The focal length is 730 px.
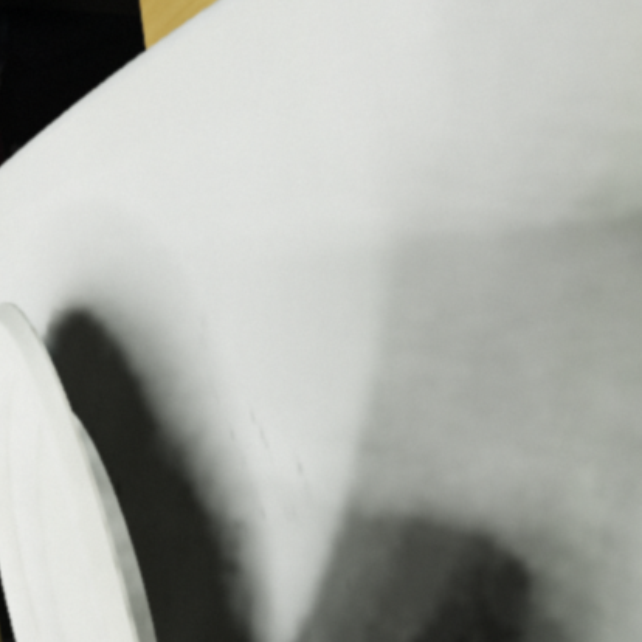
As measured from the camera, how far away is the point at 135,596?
137mm

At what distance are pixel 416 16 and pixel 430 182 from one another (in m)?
0.022

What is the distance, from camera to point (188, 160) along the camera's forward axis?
141 millimetres

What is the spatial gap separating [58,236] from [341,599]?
14.8 cm

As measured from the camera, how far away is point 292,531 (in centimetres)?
12.9

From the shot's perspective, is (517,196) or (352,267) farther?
(352,267)

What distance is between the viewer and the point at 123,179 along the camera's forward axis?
0.544 feet

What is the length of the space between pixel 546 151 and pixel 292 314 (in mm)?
57

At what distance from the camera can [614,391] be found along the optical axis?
0.253ft

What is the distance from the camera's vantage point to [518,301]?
8.7 centimetres

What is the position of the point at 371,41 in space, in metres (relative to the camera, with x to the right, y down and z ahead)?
(0.008, -0.038, 0.095)

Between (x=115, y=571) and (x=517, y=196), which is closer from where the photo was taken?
(x=517, y=196)

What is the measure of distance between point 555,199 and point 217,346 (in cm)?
8.2

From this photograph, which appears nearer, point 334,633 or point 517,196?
point 517,196

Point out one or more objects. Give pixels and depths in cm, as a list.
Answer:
- white plate (42, 528): 22.9 cm

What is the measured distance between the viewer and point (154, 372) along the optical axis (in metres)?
0.171

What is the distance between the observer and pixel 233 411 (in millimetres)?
143

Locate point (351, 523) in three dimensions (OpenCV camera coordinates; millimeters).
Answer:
(6, 33, 116)
